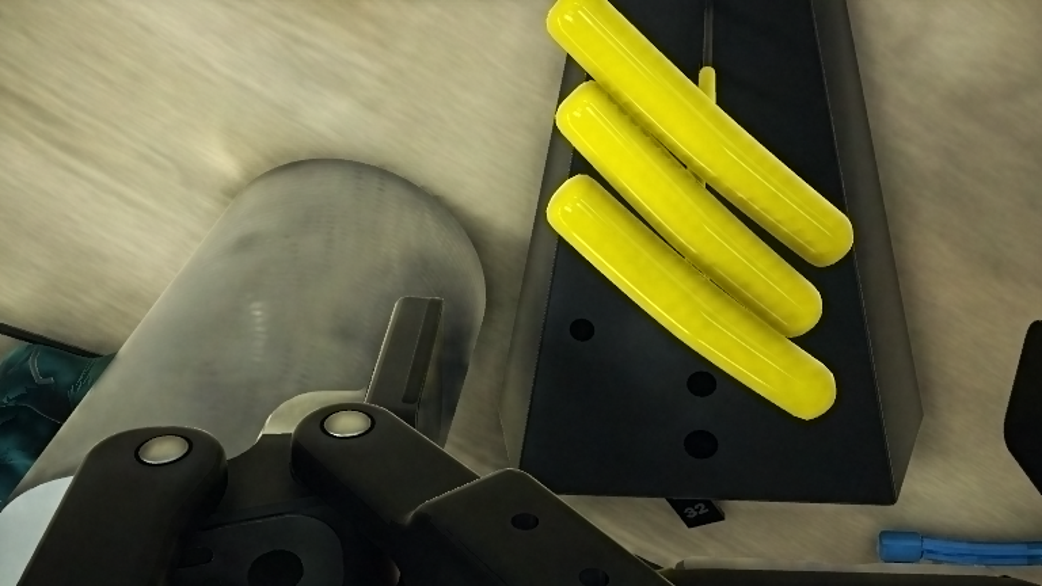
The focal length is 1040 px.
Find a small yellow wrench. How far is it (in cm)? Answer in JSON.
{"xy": [764, 365], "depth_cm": 22.2}
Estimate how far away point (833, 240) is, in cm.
22.1
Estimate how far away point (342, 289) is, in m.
0.296
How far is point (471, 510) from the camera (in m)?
0.091
